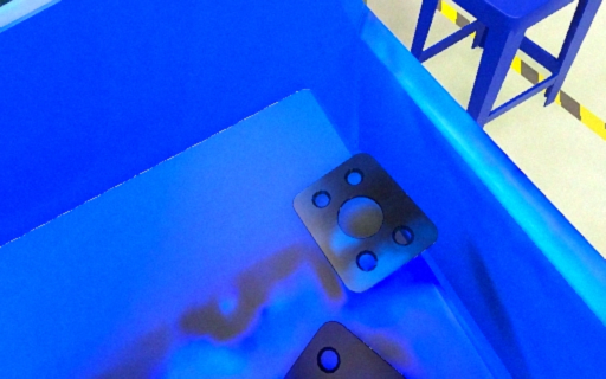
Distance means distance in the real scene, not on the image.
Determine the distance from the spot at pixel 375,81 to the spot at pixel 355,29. 1.3 inches.
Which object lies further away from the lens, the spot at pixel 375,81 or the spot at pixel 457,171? The spot at pixel 375,81.
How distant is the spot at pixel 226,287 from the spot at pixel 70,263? 3.7 inches.
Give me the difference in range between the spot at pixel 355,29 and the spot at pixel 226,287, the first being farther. 2.1 inches.
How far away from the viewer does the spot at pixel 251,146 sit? 7.1 inches.
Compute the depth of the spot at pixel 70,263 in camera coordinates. 6.9 inches.
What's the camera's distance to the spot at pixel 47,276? 6.9 inches.
